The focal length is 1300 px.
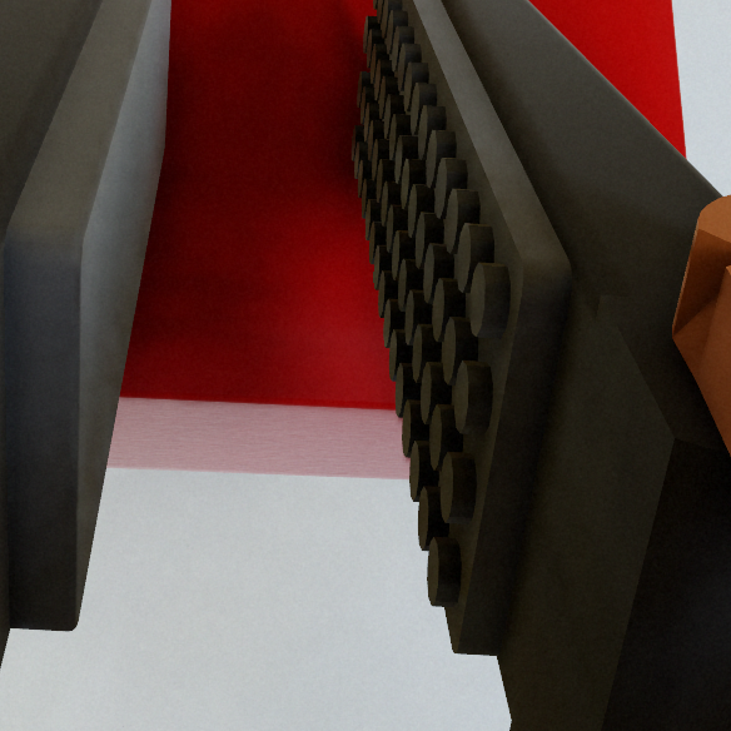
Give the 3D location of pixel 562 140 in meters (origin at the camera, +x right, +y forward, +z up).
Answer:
(0.009, 0.062, 0.011)

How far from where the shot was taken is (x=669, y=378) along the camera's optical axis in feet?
0.142

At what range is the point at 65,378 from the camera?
5.2cm

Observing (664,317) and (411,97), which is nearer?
(664,317)

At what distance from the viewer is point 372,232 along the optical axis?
94mm

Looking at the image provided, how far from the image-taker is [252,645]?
280 millimetres

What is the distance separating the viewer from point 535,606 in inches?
2.18

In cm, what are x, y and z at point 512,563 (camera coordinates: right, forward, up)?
(0.6, 5.9, -0.9)

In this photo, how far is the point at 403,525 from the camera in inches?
10.86

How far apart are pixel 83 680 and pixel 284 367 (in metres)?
0.182

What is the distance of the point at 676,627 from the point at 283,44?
8.7 centimetres

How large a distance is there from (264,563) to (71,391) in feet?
0.736

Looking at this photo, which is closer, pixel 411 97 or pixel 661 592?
pixel 661 592

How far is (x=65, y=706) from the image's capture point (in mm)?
277

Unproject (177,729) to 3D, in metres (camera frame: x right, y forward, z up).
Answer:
(-0.041, 0.285, -0.078)

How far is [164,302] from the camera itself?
112 millimetres

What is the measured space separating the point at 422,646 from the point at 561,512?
0.242m

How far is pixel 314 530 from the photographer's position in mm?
272

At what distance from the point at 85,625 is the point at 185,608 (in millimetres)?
21
